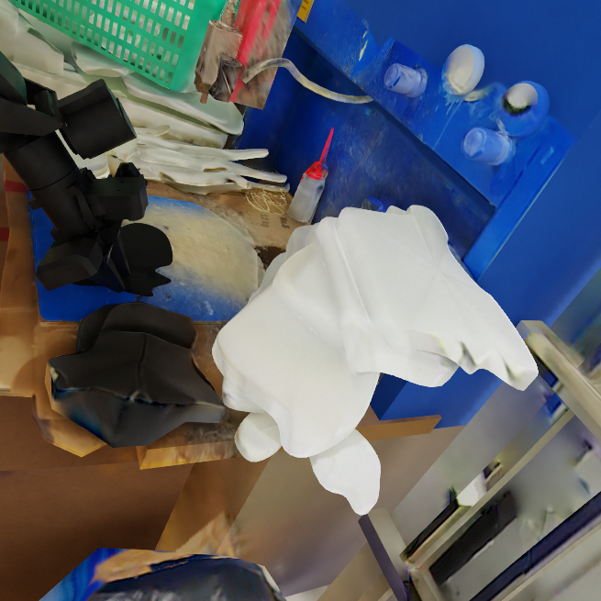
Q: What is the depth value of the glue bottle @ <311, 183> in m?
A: It's 0.964 m away.
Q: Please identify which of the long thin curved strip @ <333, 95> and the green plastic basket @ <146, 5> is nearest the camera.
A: The long thin curved strip is nearer the lens.
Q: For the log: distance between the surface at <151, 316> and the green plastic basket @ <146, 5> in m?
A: Looks like 0.548 m.
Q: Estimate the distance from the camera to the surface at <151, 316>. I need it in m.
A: 0.638 m, roughly.
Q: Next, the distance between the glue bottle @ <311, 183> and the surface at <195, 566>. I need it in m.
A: My estimate is 0.636 m.
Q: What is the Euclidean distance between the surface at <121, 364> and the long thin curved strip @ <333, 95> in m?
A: The distance is about 0.443 m.
